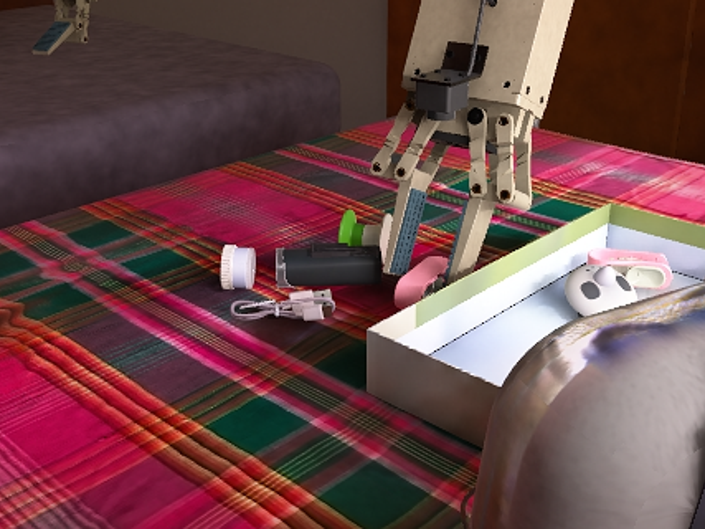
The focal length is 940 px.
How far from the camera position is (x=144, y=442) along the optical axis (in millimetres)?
452

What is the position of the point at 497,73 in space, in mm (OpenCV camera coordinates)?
(85, -111, 547)

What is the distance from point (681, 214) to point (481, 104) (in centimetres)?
24.8

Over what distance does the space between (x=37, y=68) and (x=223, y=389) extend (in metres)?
1.987

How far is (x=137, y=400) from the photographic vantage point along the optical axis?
19.16 inches

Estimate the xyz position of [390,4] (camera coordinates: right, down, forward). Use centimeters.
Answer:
(8.8, -60.3, 216.9)

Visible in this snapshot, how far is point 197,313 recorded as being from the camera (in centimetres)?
57.8

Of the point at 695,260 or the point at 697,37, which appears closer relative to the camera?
the point at 695,260

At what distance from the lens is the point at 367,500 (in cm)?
41.3

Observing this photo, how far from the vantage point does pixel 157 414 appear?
1.558ft

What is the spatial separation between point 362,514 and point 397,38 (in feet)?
6.219

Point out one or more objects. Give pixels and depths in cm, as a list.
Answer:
- small jar (245, 270): 59.1 cm
- dark grey flashlight (309, 273): 59.9 cm

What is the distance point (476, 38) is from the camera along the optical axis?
54.5 centimetres

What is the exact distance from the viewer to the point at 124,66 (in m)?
2.284

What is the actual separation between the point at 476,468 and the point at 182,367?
177 mm

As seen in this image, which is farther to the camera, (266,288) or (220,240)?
(220,240)

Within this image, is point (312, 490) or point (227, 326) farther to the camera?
point (227, 326)

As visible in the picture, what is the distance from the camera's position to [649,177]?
80.3 centimetres
